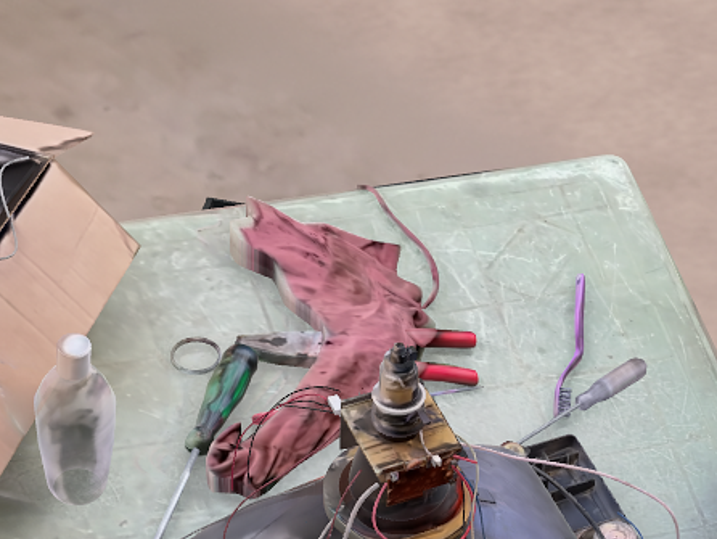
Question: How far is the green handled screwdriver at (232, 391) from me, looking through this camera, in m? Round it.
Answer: 3.0 m

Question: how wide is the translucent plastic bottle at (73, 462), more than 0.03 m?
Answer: yes

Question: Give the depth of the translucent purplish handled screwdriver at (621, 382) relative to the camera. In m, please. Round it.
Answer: 3.1 m

